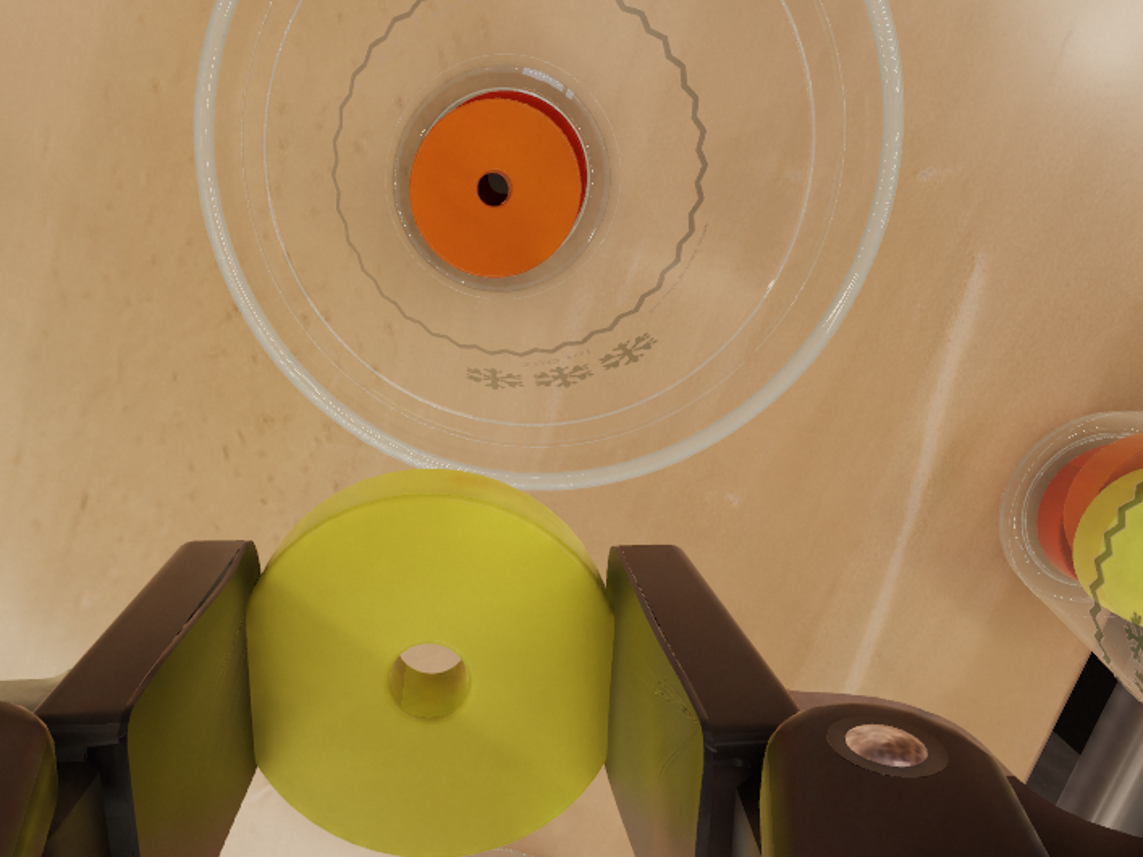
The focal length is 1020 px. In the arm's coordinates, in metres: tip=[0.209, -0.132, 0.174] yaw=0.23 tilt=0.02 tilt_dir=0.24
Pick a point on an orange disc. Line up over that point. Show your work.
Orange disc: pixel (456, 227)
Going straight down, the gripper lands at: (434, 386)
Error right in the picture: about 0.005 m
Error up in the picture: about 0.039 m
Picture right, in the arm's axes = (cos(yaw), sin(yaw)) = (cos(0.23), sin(0.23)) = (0.974, 0.228)
Picture up, in the arm's axes = (-sin(yaw), cos(yaw)) = (-0.228, 0.974)
Move = error right * picture right + error up * picture up = 0.005 * (0.974, 0.228) + 0.039 * (-0.228, 0.974) = (-0.004, 0.039) m
Goal = tip + move = (0.209, -0.132) + (-0.004, 0.039) = (0.205, -0.093) m
Length of the move = sqrt((-0.004)^2 + 0.039^2) = 0.039 m
Lined up already (within 0.02 m)? 0.039 >= 0.02, so no
